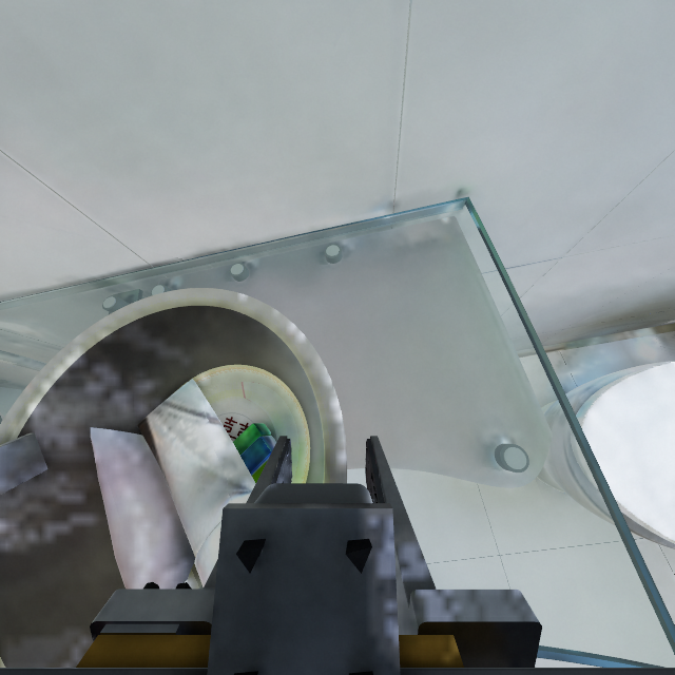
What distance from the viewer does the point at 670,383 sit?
1.655ft

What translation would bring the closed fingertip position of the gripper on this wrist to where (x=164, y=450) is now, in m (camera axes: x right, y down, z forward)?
(-0.126, 0.020, 0.053)

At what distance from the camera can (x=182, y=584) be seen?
6.2cm

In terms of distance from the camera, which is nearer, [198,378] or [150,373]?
[150,373]

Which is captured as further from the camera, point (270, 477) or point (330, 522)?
point (270, 477)

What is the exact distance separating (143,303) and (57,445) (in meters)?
0.118

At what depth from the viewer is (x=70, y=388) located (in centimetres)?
18.2

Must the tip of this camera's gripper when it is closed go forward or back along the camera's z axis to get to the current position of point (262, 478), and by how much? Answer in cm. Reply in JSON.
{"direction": "back", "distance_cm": 3.2}

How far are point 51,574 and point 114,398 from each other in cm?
10.8

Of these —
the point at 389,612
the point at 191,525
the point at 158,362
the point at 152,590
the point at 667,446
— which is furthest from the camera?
the point at 667,446

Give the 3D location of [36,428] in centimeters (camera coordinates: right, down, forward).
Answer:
(-20.4, 6.2, 17.0)

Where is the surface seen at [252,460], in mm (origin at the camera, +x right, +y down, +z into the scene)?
(-64, 92, 188)

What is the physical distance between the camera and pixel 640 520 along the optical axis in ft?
1.421

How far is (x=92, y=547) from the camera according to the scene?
17.2cm

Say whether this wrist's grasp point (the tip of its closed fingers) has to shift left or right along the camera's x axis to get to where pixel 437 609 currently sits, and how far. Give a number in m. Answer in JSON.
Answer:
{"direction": "right", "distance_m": 0.027}

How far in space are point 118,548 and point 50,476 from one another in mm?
92

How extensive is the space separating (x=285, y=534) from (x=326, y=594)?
0.010m

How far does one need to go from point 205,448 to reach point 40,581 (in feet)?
0.355

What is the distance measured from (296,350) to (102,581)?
19.6 cm

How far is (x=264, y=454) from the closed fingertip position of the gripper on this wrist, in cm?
7.6

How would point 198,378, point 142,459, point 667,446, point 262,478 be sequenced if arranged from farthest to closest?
1. point 667,446
2. point 198,378
3. point 142,459
4. point 262,478

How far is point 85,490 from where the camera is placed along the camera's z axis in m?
0.186

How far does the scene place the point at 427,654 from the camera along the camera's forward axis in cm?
5.0

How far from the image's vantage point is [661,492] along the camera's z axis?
440mm

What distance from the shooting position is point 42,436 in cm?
17.3

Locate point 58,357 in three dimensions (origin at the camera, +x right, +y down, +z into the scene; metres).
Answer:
(-0.195, 0.014, 0.175)

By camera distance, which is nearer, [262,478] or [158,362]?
[262,478]
